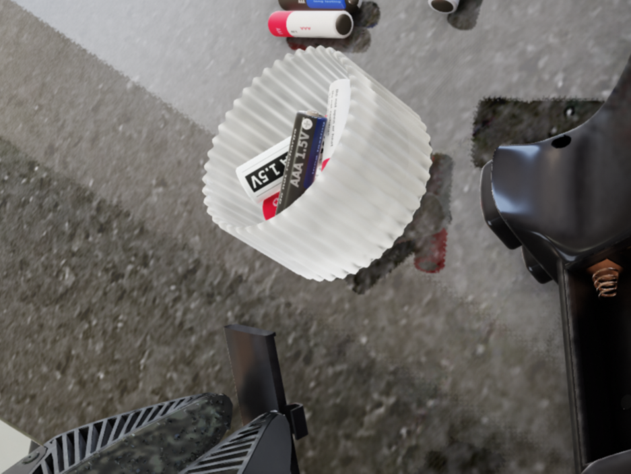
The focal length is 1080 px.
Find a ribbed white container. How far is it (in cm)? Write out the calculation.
Pixel: (361, 217)
Opposite edges: (255, 248), (382, 85)
Size in the image = √((382 - 255)² + (248 - 85)²) = 207 px
Real size ≈ 6.5 cm
Depth = focal length · real size / size in the image = 1080 · 6.5 / 207 = 33.9 cm
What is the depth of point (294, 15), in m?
0.428
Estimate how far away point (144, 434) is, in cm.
29.0
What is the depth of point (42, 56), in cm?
62.3
